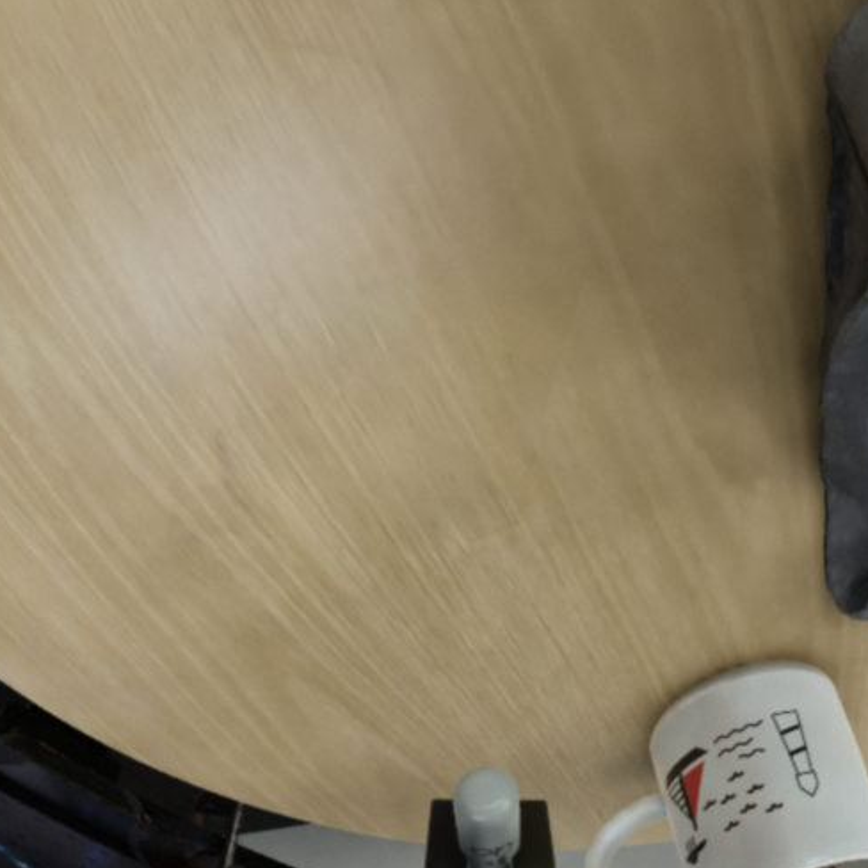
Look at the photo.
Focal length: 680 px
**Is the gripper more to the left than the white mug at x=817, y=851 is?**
Yes.

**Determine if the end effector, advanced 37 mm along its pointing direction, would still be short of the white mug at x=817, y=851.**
Yes.

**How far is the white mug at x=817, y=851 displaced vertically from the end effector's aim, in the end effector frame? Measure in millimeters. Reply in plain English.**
To bring the jaws onto the white mug at x=817, y=851 vertically in the wrist view, the gripper should travel 85 mm down.

